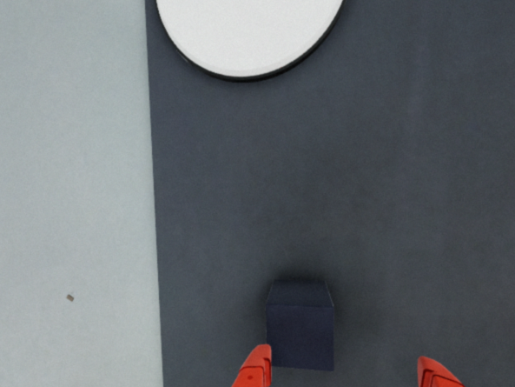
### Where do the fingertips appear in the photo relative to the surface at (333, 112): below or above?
below

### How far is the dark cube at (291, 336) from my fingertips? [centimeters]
0.9

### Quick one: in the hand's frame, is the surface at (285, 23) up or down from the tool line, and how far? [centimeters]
14.2 up

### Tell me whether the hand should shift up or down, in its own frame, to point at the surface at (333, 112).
up

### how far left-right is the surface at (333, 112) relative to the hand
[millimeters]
20 right

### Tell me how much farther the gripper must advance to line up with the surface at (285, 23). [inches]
2.3

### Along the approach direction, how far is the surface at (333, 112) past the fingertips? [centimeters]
5.3

